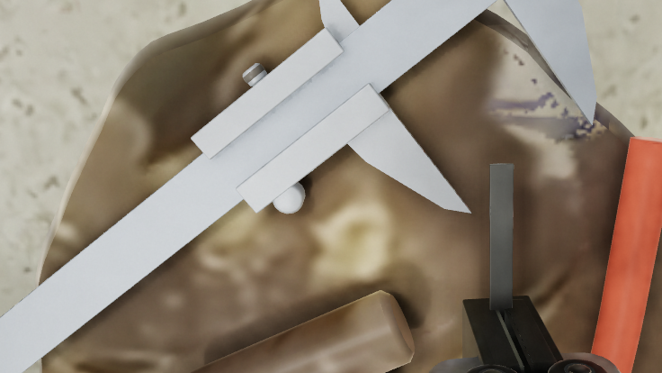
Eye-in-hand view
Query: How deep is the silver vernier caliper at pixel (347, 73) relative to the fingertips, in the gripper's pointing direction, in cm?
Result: 1.1 cm.
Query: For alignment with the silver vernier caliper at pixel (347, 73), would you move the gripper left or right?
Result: Left.
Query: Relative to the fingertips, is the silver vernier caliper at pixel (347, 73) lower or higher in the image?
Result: Higher.
